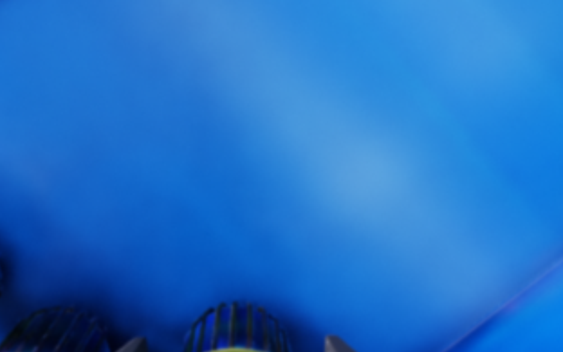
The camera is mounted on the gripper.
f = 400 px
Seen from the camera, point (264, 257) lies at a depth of 11.6 centimeters.
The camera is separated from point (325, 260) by 11.8 centimeters.
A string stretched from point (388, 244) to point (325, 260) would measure 1.8 centimeters.
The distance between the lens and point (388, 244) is 11.8 centimeters.
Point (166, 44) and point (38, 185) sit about 5.1 centimeters from each other.
